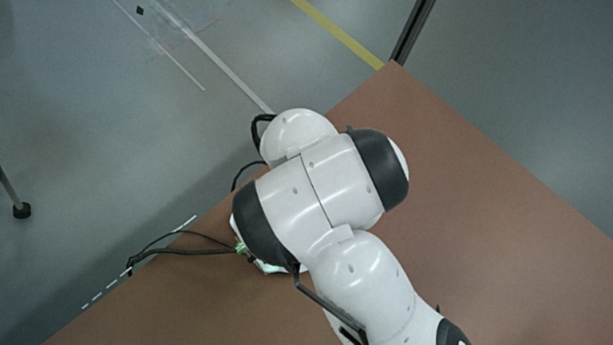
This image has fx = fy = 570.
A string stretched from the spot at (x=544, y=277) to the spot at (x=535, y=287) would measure four centimetres.
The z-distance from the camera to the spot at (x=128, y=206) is two hundred six centimetres.
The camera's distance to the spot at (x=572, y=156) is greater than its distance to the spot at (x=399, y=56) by eighty-nine centimetres.
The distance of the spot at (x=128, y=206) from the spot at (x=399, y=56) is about one hundred ten centimetres.
